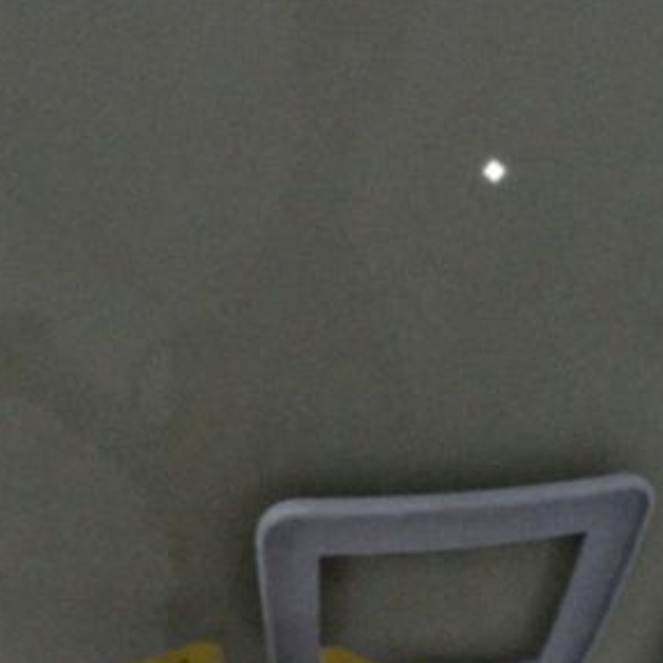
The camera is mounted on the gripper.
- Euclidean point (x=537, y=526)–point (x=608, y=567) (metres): 0.029
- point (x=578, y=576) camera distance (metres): 0.117
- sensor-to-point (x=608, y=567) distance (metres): 0.115
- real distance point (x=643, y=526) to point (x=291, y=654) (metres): 0.091
